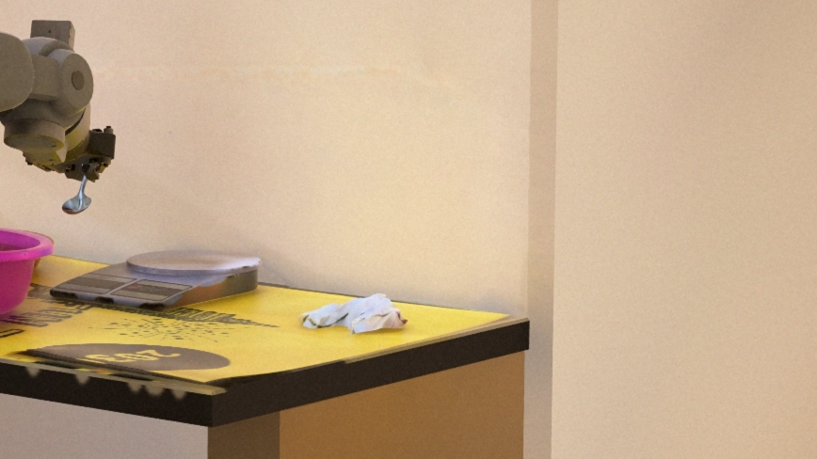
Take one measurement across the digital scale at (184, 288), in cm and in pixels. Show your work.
Real span: about 22.9 cm
Edge pixels: (50, 291), (257, 272)
Span in pixels = sqrt((257 - 50)^2 + (291 - 272)^2) = 208 px
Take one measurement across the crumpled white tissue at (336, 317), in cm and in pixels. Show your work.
Real span: about 11.0 cm
Edge pixels: (298, 322), (399, 309)
Span in pixels = sqrt((399 - 298)^2 + (322 - 309)^2) = 102 px
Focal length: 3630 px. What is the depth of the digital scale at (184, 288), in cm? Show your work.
Distance = focal length * real span / span in pixels = 3630 * 22.9 / 208 = 399.6 cm
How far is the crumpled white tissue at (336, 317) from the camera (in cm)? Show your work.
Distance = focal length * real span / span in pixels = 3630 * 11.0 / 102 = 391.5 cm
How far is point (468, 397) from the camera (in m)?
3.77
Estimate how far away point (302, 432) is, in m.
3.54
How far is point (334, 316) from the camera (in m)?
3.77
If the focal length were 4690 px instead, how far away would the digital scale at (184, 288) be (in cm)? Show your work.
Distance = focal length * real span / span in pixels = 4690 * 22.9 / 208 = 516.4 cm
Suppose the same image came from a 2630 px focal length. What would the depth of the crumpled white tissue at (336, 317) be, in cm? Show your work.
Distance = focal length * real span / span in pixels = 2630 * 11.0 / 102 = 283.6 cm
